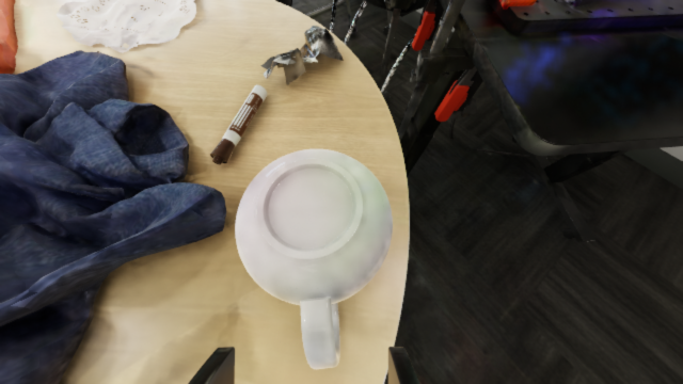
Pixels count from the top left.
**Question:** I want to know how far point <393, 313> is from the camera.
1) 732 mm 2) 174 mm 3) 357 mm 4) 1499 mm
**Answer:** 2) 174 mm

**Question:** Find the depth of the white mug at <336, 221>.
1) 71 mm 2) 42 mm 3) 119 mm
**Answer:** 3) 119 mm

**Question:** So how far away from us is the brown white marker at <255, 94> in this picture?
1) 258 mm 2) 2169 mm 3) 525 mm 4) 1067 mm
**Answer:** 1) 258 mm

